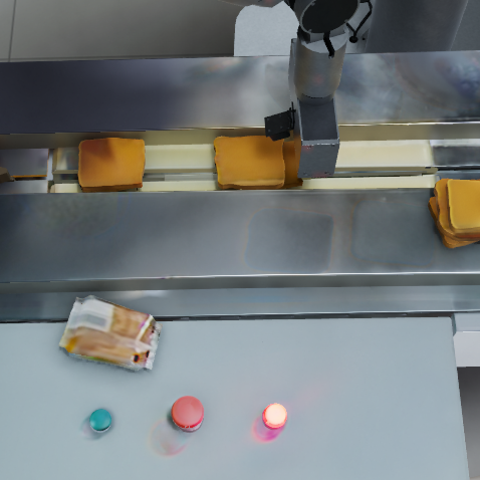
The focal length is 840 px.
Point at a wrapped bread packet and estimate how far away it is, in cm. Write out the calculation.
Location: (102, 339)
Opposite edges: (68, 320), (155, 350)
Size in the image = sqrt((155 - 68)^2 + (350 - 320)^2) = 92 px
Physical size: about 11.2 cm
Depth = focal length * physical size / size in the image = 840 * 11.2 / 92 = 102.3 cm
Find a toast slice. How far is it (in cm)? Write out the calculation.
Location: (102, 161)
Opposite edges: (78, 164), (145, 164)
Size in the image = 145 - 78 = 67 px
Physical size: about 8.7 cm
Depth = focal length * physical size / size in the image = 840 * 8.7 / 67 = 109.1 cm
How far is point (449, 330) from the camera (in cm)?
102.2
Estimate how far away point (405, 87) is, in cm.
111.8
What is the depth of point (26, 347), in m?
1.018
